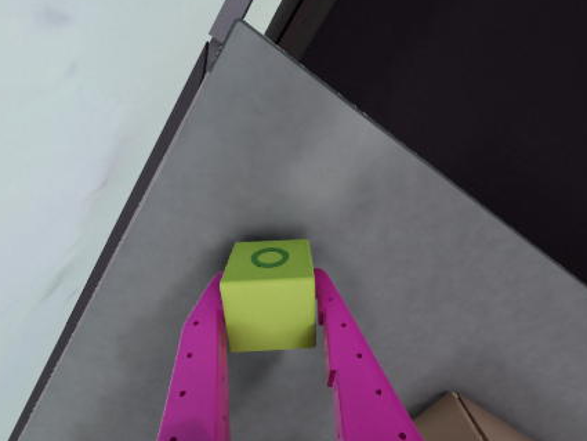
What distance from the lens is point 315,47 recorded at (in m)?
0.74

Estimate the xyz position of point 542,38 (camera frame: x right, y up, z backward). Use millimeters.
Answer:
(688, 506, -741)

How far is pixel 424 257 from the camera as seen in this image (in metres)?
0.13

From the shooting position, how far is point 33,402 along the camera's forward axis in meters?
0.17

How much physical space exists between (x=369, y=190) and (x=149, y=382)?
0.522 ft

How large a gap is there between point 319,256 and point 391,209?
0.04 metres

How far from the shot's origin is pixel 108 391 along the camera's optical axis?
0.530 feet

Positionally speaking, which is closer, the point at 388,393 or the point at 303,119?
the point at 388,393

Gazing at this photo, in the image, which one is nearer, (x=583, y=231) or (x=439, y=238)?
(x=439, y=238)

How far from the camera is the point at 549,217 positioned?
944mm

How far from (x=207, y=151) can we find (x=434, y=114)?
882 millimetres

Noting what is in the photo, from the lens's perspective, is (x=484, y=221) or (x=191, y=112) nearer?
(x=191, y=112)

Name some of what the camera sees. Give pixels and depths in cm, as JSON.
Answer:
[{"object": "green cube", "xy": [275, 311], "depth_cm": 9.4}]

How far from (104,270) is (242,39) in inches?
4.85

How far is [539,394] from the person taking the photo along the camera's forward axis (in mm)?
171

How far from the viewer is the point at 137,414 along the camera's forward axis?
0.553ft

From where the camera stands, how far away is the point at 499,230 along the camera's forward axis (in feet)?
0.42

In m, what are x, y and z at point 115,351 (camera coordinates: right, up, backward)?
(-0.095, -0.069, -0.151)
